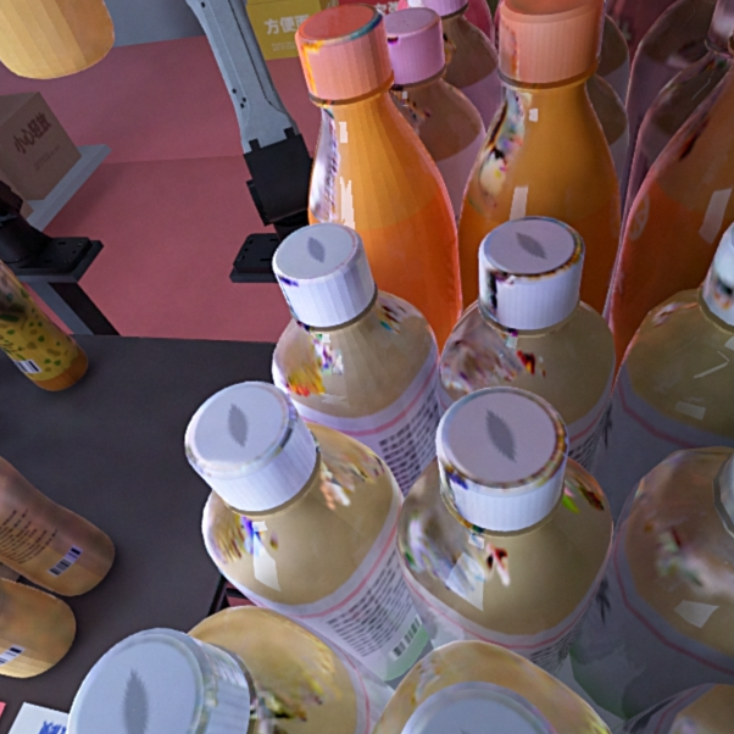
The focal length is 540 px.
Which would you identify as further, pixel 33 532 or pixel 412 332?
pixel 33 532

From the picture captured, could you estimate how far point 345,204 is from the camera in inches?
8.36

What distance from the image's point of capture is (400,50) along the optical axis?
0.775ft

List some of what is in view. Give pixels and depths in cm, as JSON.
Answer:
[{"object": "green capped tea bottle", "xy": [32, 349], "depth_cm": 60.4}, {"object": "milk tea bottle", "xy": [28, 528], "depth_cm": 41.0}]

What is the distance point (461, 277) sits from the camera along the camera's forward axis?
9.60 inches

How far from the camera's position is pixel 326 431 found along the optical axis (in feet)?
0.588

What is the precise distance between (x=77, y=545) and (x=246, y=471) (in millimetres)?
410

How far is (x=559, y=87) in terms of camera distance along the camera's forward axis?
6.70 inches

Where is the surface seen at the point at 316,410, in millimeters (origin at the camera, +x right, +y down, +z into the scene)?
(-19, 16, 198)

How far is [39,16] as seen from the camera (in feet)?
0.899

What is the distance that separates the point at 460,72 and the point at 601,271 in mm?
148

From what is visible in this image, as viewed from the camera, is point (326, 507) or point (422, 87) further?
point (422, 87)

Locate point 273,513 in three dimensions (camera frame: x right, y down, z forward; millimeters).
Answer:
(-25, 40, 144)

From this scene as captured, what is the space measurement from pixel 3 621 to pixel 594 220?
468mm

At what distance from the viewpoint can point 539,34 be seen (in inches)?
6.34

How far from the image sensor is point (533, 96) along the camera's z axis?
0.177 metres

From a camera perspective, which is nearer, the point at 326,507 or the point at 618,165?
the point at 326,507

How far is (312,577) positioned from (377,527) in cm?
2.5
